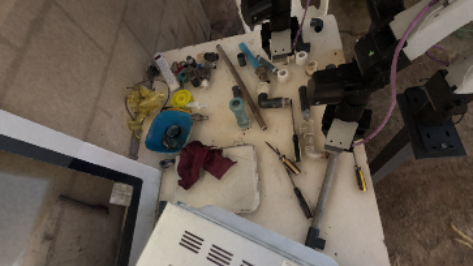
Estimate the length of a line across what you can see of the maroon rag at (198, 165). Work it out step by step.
True size ≈ 16.0 cm
Opposite edges: (180, 186), (215, 148)
Size in the image = sqrt((215 - 180)^2 + (186 - 148)^2) = 52 px
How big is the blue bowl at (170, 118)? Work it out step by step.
True size ≈ 16.4 cm
Opposite edges: (163, 153), (174, 110)
Size in the image = sqrt((174 - 163)^2 + (153 - 110)^2) = 44 px
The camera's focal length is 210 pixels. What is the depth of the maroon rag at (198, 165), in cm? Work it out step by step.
Depth = focal length * true size / size in the image = 210 * 16.0 / 52 = 64.6 cm
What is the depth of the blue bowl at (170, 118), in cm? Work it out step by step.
Depth = focal length * true size / size in the image = 210 * 16.4 / 44 = 78.3 cm
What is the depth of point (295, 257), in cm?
33.9
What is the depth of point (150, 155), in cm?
80.4
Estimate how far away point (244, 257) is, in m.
0.34
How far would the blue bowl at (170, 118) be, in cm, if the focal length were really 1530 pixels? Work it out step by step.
Depth = focal length * true size / size in the image = 1530 * 16.4 / 44 = 570.3 cm
